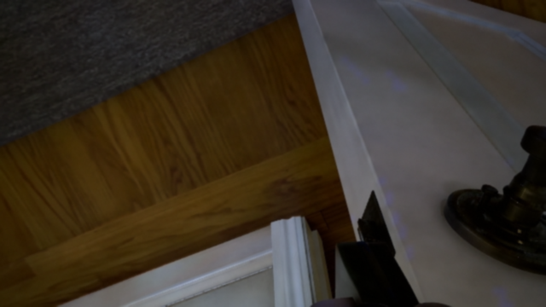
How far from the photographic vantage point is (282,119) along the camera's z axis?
127.3 cm

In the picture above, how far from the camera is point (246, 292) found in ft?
3.982

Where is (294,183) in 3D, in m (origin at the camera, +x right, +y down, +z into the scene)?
(0.044, 0.062, 1.333)

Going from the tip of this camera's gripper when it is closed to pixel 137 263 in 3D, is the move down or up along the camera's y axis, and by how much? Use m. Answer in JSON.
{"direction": "down", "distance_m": 0.204}

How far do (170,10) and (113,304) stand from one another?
610mm

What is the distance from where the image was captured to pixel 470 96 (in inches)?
22.39

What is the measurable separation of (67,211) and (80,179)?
8.2 centimetres

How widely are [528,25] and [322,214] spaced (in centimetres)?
54.3

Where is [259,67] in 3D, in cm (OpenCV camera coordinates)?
(-2.5, -16.0, 122.7)

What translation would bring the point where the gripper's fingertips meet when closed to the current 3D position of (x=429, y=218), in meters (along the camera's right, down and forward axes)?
(0.051, -0.002, 0.139)

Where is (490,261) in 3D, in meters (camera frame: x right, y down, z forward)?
(0.095, 0.047, 0.287)

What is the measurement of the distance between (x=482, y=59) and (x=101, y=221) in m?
0.905

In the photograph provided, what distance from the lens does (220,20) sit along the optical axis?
1181 millimetres

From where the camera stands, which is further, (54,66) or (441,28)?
(54,66)

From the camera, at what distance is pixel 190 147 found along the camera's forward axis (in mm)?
1292

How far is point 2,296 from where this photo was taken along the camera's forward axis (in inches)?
56.22

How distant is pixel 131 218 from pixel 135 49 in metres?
0.364

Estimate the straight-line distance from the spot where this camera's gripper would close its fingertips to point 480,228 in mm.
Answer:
150

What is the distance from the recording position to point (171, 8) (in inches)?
46.00

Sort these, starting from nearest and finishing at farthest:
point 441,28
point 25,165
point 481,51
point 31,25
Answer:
point 481,51
point 441,28
point 31,25
point 25,165

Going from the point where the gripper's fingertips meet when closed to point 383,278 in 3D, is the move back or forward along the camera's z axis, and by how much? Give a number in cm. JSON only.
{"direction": "back", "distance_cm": 2.5}

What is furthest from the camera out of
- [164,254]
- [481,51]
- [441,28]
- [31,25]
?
[164,254]

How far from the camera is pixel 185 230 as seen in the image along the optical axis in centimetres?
137.2

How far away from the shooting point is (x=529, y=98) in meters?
0.596

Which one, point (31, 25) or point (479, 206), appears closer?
point (479, 206)

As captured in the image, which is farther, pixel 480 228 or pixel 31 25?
pixel 31 25

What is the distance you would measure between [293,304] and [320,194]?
0.975 ft
